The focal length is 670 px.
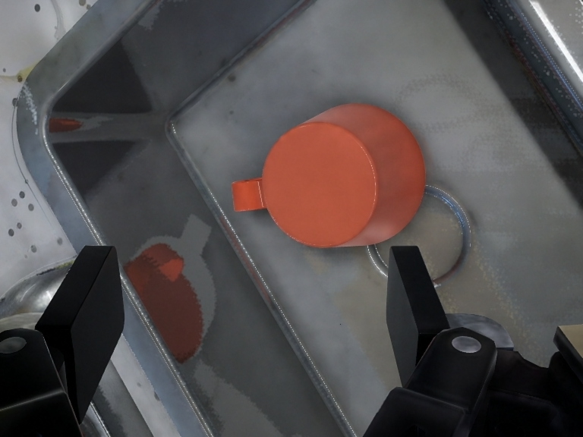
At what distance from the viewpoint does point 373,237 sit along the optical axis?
0.252 metres

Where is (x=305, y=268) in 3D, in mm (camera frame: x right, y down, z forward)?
(6, 22, 291)

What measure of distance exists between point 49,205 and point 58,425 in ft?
0.584

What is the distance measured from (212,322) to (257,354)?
0.025m

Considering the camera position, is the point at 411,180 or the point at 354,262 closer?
the point at 411,180

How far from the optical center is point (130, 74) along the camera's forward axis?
0.256 meters

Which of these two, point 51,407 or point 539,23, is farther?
point 539,23

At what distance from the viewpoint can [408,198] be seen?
0.253 meters

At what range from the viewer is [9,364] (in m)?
0.111

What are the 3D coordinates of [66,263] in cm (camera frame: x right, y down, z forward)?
(-7.5, 1.5, 22.3)

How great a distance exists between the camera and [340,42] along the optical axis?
0.269 meters

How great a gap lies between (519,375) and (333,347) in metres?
0.178

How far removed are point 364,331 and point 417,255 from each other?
0.455ft

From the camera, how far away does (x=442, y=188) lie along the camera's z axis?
0.857ft

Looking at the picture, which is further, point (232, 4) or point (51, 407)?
point (232, 4)

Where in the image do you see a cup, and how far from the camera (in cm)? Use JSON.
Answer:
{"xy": [376, 182], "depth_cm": 22.9}

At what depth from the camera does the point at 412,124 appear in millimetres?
262

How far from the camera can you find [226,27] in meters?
0.260
